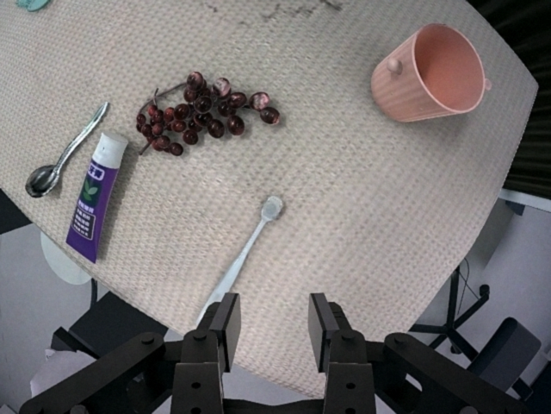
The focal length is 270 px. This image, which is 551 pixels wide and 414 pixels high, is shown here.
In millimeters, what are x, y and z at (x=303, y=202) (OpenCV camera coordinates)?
(29, -5, 279)

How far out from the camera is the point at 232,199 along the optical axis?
0.907 ft

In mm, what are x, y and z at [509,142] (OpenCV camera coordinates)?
(331, -91, 274)

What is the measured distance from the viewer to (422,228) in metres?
0.290

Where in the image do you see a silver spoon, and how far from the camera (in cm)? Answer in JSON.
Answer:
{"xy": [41, 180], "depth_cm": 25.0}

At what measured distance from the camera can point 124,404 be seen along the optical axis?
58 mm

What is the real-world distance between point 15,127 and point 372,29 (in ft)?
1.611

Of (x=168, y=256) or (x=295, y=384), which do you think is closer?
(x=168, y=256)

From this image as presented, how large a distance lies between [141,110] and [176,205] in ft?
0.362

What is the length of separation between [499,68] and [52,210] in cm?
64.6

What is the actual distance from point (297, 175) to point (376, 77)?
0.434 ft

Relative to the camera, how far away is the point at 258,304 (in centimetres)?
29.9

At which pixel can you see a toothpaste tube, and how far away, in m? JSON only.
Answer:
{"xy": [87, 246], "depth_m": 0.259}

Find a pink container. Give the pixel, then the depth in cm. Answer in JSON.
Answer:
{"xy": [421, 84], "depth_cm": 16.8}

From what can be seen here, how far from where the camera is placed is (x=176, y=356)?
0.079m

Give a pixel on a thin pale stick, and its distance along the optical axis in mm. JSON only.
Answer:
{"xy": [271, 203], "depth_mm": 264}

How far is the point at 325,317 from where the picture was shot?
10.2cm

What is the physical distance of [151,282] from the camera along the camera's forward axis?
290mm

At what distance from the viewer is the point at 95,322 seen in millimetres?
356

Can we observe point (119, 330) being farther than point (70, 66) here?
Yes
